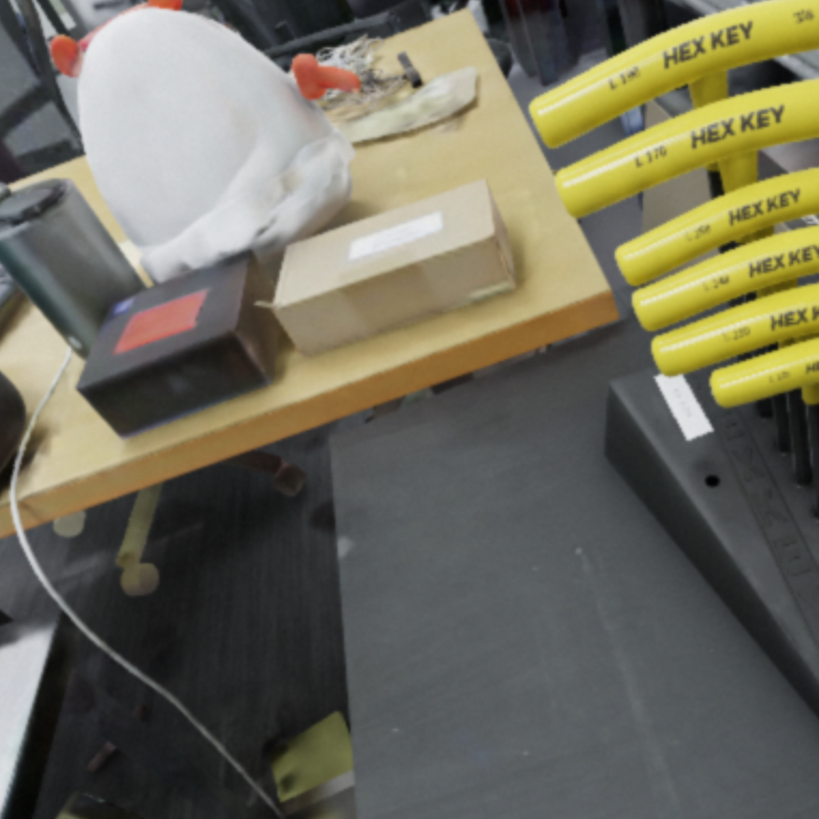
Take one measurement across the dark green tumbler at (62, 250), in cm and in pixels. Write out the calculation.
Physical size ≈ 7.8 cm
Endpoints: (19, 287), (100, 220)
Size in the image = √((100 - 19)² + (287 - 220)²) = 105 px
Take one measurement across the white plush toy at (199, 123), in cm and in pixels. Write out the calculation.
Physical size ≈ 19.3 cm
Endpoints: (96, 183), (314, 58)
Size in the image = √((314 - 96)² + (183 - 58)²) = 251 px
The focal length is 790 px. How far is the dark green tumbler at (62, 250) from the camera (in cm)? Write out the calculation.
Depth = focal length · physical size / size in the image = 790 · 7.8 / 105 = 58.7 cm
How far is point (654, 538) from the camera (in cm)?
38.6
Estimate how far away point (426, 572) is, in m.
0.415
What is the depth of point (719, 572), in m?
0.346
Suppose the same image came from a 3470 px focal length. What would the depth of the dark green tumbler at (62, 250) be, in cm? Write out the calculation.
Depth = focal length · physical size / size in the image = 3470 · 7.8 / 105 = 257.8 cm
